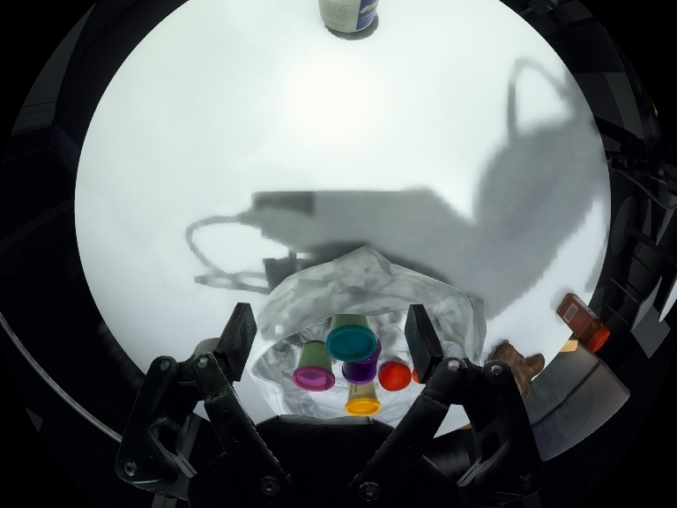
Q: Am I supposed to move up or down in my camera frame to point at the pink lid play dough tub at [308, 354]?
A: down
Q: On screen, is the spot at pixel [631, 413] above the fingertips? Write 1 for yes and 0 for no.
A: 0
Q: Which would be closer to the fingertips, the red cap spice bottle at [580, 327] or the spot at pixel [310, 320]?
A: the spot at pixel [310, 320]
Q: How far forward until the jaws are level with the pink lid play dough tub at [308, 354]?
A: 7.1 cm
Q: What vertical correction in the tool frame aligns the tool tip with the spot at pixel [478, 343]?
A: down by 11.8 cm
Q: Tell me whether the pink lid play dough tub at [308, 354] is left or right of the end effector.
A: left
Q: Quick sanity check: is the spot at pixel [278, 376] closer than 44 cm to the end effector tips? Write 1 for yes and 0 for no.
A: 1
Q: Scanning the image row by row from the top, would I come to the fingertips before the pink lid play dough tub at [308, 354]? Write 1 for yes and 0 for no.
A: 1
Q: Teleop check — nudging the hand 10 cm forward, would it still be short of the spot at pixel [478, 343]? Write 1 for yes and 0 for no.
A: 0
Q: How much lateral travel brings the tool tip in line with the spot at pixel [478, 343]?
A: right by 17.1 cm
